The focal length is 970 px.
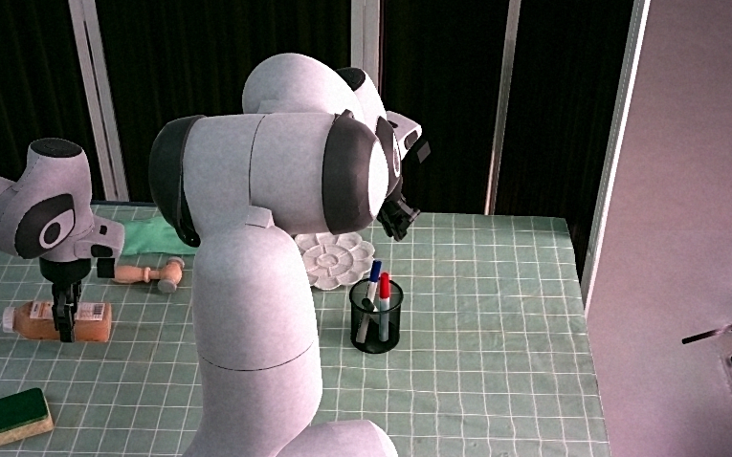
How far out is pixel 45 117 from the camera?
207.1 cm

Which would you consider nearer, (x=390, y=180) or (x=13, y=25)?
(x=390, y=180)

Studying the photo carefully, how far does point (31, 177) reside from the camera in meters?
1.34

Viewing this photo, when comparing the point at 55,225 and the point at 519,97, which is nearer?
the point at 55,225

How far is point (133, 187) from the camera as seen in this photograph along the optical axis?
221.0 cm

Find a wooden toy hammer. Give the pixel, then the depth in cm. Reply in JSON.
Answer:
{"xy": [168, 274], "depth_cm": 173.1}

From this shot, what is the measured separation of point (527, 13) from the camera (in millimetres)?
2082

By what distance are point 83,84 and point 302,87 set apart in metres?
1.24

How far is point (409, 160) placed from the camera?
2.12 metres

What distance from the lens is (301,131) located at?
853 millimetres

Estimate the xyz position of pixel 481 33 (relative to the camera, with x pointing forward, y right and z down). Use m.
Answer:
(2.101, 0.251, -0.421)

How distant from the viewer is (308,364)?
86.8 cm

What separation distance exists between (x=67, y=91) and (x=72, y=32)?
133 millimetres

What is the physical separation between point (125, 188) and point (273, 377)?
1.46 meters

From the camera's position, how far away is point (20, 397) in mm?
1500

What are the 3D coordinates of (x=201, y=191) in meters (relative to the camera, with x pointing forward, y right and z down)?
(0.855, -0.144, -0.032)

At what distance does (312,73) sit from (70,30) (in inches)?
47.18

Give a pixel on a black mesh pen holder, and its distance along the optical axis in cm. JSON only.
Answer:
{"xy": [376, 339], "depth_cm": 159.6}

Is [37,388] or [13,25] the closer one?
[37,388]
